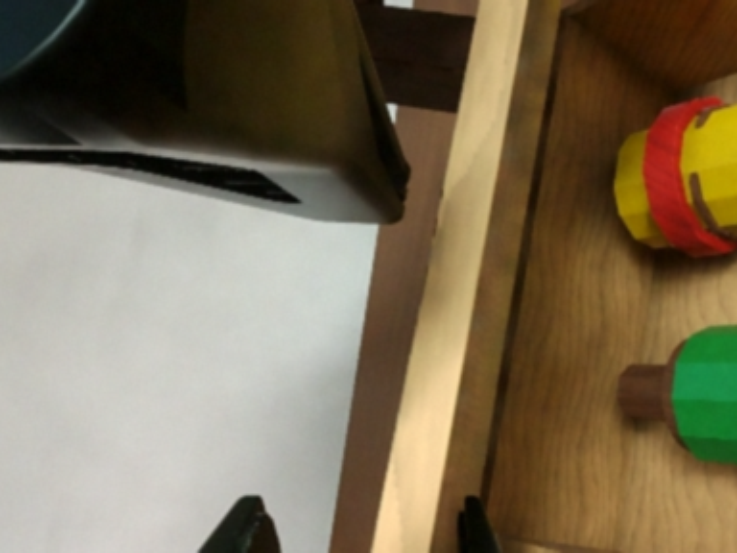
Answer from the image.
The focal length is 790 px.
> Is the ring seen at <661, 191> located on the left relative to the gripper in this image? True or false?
false
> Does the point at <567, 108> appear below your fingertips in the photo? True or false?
false
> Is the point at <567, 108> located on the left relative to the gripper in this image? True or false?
false
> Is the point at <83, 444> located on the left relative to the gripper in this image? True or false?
true
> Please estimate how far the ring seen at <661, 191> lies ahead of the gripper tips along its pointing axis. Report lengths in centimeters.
14.5 centimeters
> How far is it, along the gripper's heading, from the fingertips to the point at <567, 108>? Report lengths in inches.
7.5 inches
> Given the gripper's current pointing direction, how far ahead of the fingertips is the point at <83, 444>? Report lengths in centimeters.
16.0 centimeters
